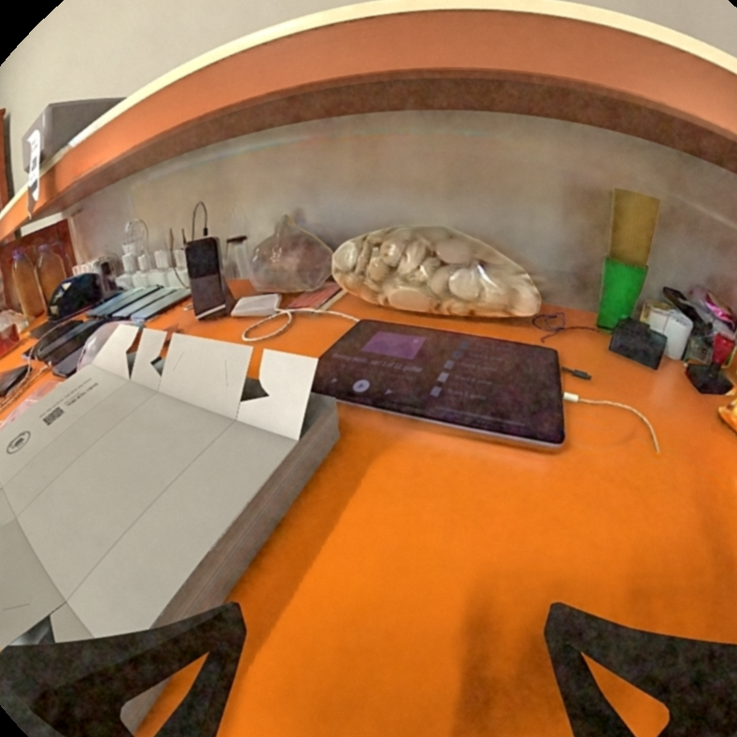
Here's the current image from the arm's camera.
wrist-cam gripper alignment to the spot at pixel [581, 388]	Right: 19.7 cm and up: 5.4 cm
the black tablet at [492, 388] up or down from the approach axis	Up
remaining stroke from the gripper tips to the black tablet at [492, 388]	23.8 cm
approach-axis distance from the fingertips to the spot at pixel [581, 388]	25.2 cm
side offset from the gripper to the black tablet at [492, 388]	Right: 9.1 cm
